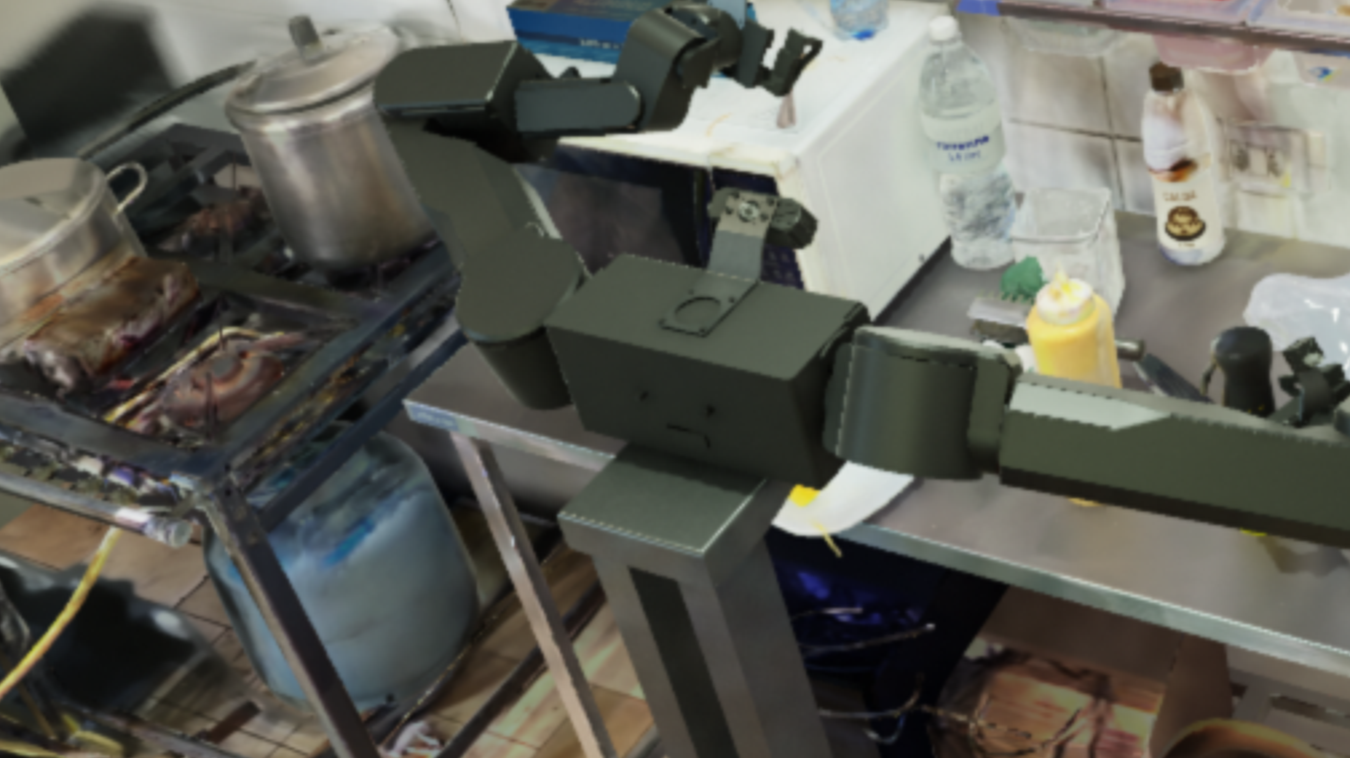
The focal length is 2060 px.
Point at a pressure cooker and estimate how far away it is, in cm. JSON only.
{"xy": [317, 95], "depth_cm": 287.8}
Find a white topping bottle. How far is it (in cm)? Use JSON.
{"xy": [1174, 167], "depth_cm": 240.0}
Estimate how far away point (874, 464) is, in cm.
160.4
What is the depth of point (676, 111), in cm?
196.9
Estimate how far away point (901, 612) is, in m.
2.623
